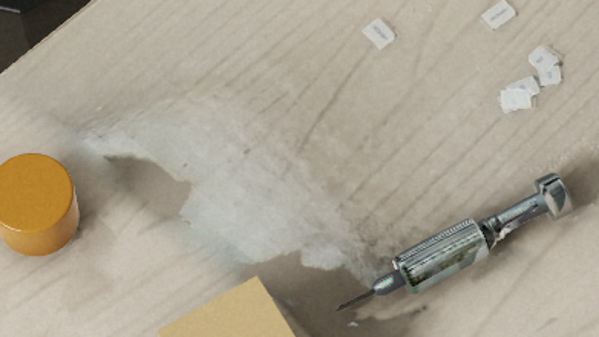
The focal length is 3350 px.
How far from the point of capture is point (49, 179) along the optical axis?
1359mm

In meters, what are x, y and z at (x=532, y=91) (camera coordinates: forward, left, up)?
(1.393, -0.097, 0.032)

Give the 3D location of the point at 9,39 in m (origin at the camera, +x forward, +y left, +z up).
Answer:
(2.016, 0.174, 0.078)

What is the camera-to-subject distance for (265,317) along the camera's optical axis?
1322mm

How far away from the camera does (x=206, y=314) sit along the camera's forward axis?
1324mm

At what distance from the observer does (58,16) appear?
2006 millimetres

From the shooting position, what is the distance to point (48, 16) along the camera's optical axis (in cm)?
199.9

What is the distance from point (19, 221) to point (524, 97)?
216 millimetres

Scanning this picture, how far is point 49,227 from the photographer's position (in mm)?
1351

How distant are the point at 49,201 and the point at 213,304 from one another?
0.083 m

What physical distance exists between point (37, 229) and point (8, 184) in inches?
0.93

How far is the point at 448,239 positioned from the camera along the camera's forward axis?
1.349 m

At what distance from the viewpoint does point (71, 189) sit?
135.7 cm

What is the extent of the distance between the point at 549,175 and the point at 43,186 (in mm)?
205
